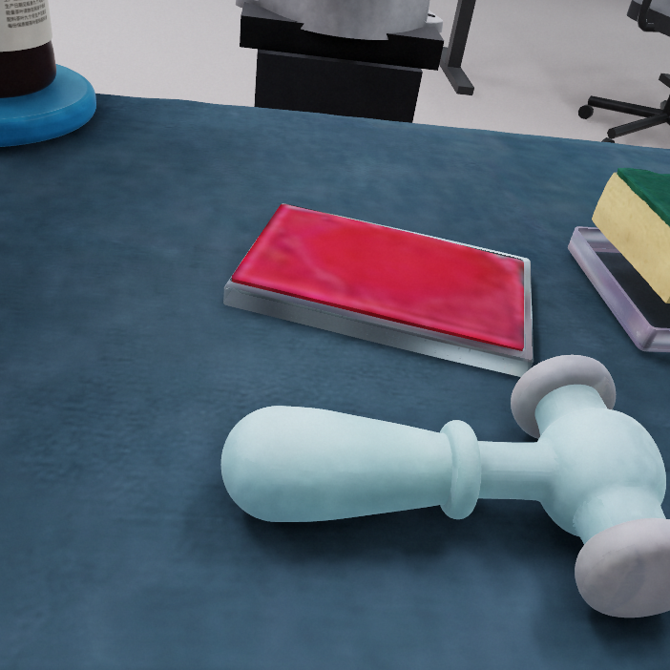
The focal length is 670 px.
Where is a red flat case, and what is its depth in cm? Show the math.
Position in the image: (314, 253)
Edge pixels: (247, 253), (532, 319)
Size in the image = sqrt((532 - 247)^2 + (319 - 253)^2) = 293 px
True size: about 12.0 cm
Depth = focal length * true size / size in the image = 670 * 12.0 / 293 = 27.4 cm
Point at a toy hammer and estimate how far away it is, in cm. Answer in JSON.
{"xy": [584, 449], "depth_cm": 18.1}
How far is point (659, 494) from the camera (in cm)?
18.0
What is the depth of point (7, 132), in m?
0.343
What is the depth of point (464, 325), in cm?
25.9
